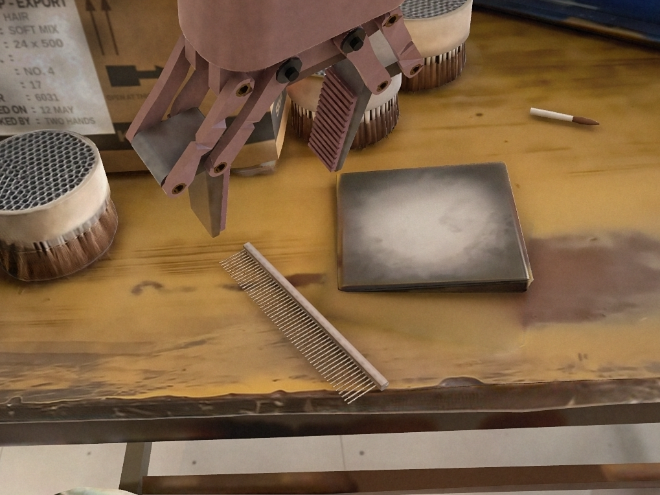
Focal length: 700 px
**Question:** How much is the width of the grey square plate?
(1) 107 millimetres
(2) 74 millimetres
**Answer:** 1

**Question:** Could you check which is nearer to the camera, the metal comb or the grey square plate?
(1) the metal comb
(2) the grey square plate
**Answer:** 1

